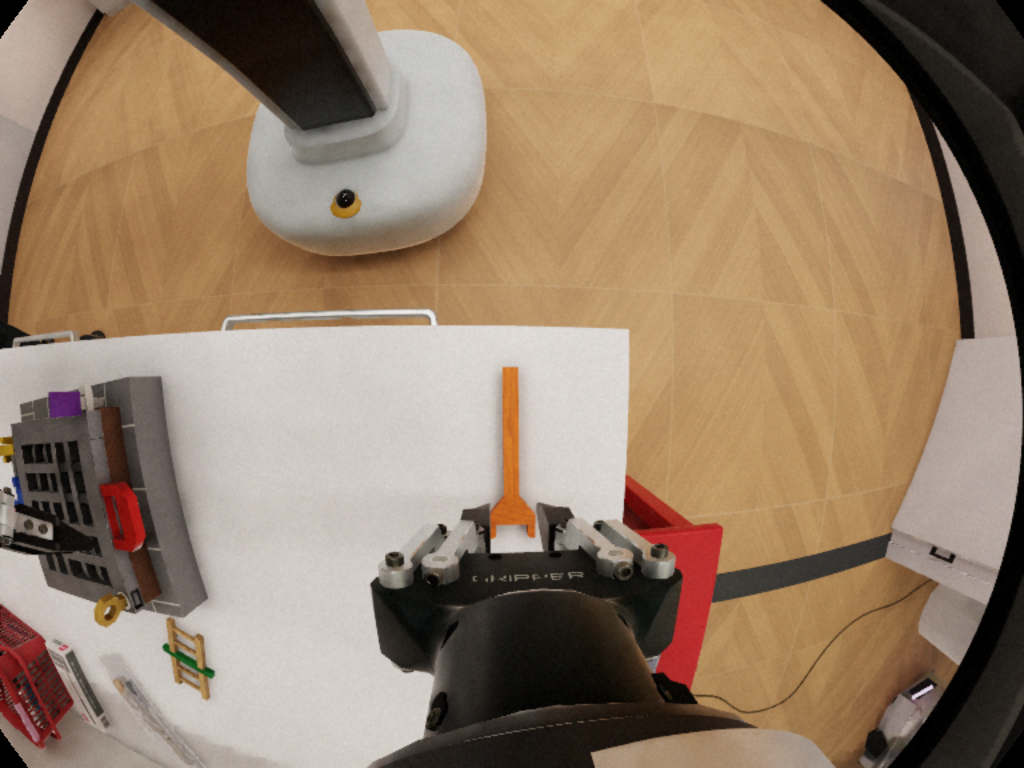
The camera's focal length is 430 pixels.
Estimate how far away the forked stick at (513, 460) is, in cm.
28.0
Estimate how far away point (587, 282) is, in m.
1.029
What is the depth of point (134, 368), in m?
0.263
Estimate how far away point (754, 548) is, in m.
1.064
